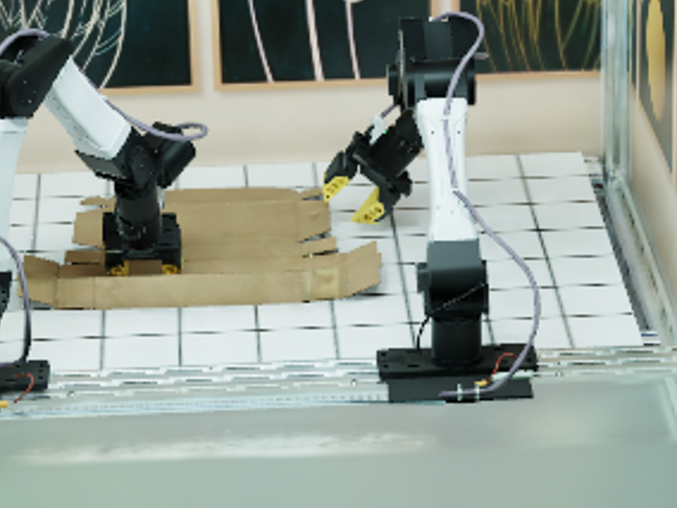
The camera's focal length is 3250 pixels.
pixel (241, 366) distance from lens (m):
4.11
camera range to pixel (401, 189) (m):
4.46
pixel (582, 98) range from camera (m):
4.81
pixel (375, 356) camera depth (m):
4.13
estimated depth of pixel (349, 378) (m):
4.07
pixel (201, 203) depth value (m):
4.63
